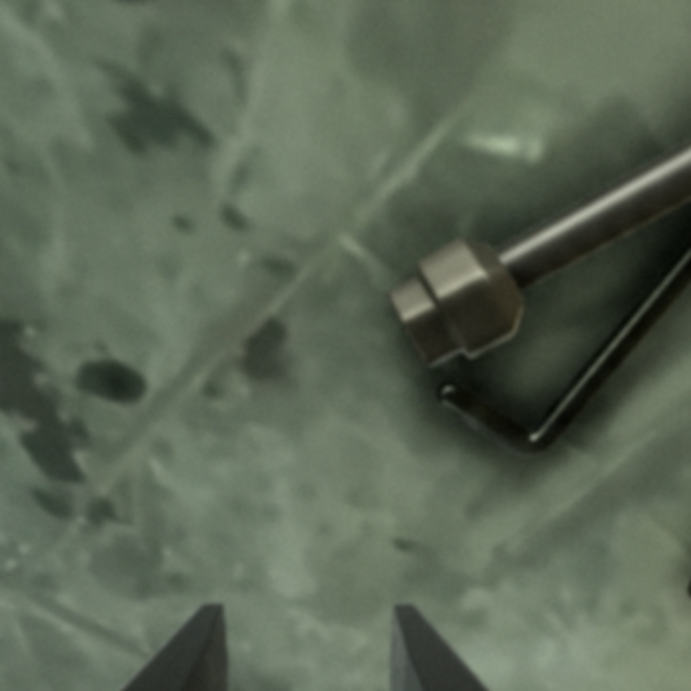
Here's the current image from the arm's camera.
In this image, the depth of pixel (627, 138) is roughly fourteen centimetres.
The direct distance between pixel (95, 336) and the short hex key located at (593, 374) works out to ten centimetres.
The short hex key located at (593, 374) has a depth from the camera of sixteen centimetres.
The distance from pixel (97, 148) to pixel (627, 138) is nine centimetres.
The distance from the camera to pixel (97, 148) is fourteen centimetres.
